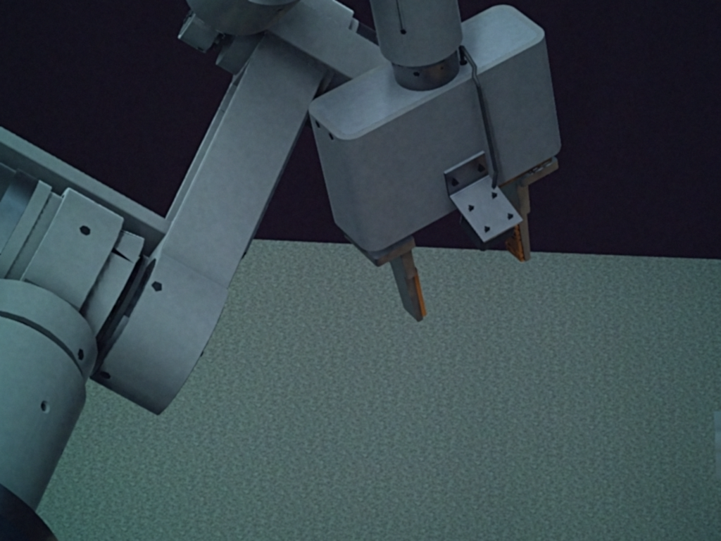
[request] Judging from the image, how far is the point at column 465, row 52 from the point at column 35, row 414? Report lengths in metres. Just the number.
[reply] 0.31
[request] How far is the point at column 487, row 179 from where the picture was taken? Report lengths in metres. Just the number.
[reply] 1.37
[request] I want to know how far the point at column 453, row 198 is from the camera. Report lengths in metres. Just the number.
[reply] 1.36
[request] Is the point at column 258, row 156 at less than 2.5 metres from the camera?
[reply] yes
[request] How much is the distance from the point at column 258, row 156 to the point at column 453, row 198? Report lengths in metres. Just the number.
[reply] 0.15
[request] Using depth, how far is the point at column 39, row 459 from the point at column 487, row 179? Report lengths in metres. Just the number.
[reply] 0.30
